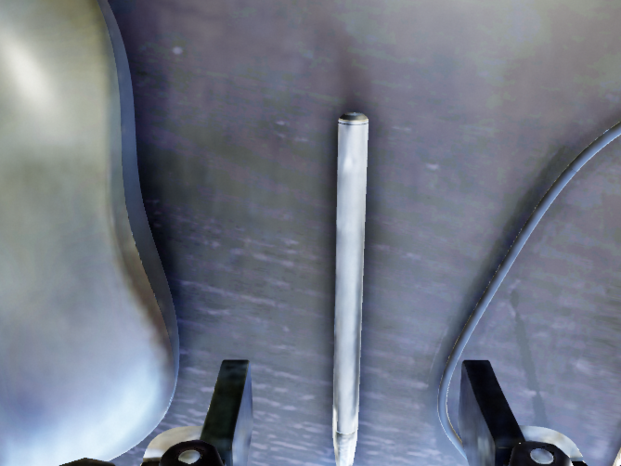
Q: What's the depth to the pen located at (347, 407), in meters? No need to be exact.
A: 0.23 m
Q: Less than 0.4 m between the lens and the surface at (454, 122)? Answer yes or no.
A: yes
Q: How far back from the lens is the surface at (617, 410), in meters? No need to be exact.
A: 0.24 m
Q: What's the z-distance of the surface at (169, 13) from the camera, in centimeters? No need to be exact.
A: 20 cm
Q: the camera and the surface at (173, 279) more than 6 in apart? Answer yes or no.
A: yes
